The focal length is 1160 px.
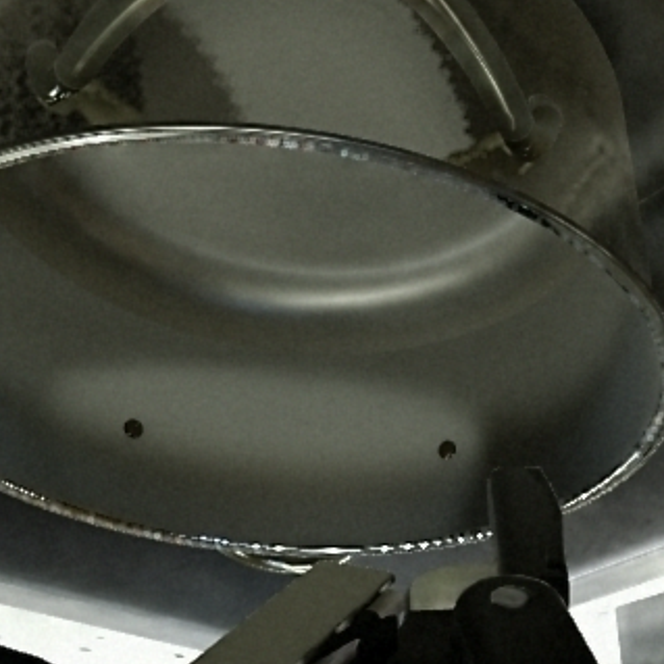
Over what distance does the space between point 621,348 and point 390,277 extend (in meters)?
0.07

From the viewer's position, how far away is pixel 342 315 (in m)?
0.26

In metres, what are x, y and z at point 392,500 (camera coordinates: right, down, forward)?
(0.013, 0.035, 0.239)

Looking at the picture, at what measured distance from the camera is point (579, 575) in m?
0.22

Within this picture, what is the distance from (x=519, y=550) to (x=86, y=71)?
75 mm

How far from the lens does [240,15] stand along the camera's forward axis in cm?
14.6

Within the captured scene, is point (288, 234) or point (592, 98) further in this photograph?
point (288, 234)

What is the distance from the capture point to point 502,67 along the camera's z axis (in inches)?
5.11

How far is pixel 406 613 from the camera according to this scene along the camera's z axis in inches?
5.16

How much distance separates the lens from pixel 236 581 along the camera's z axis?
0.892 ft

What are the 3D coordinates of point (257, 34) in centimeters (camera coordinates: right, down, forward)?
(-0.9, -3.6, 14.4)

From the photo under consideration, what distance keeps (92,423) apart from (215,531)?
0.108 ft

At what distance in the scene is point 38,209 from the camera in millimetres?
237

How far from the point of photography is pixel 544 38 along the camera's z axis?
16.5 cm

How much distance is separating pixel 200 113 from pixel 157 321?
0.12m

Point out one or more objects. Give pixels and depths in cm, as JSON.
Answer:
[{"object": "silver metal pot", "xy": [88, 286], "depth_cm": 24.5}]
